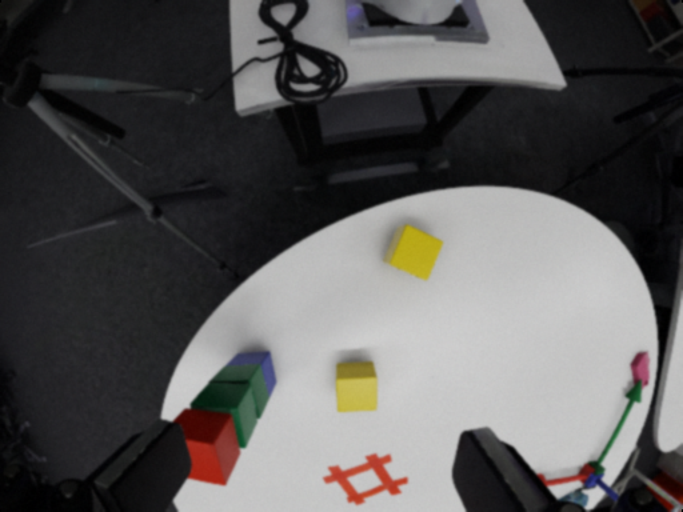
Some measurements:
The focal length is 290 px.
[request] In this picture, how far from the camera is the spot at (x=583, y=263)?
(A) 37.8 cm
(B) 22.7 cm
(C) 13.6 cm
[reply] A
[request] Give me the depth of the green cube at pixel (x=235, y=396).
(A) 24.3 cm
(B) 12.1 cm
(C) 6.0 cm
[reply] A
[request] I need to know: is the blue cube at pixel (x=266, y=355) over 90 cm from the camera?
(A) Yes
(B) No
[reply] B
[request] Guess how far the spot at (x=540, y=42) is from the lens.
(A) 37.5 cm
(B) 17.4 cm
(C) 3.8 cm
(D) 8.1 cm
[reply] A
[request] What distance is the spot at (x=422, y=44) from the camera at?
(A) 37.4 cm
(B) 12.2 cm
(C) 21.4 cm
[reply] A
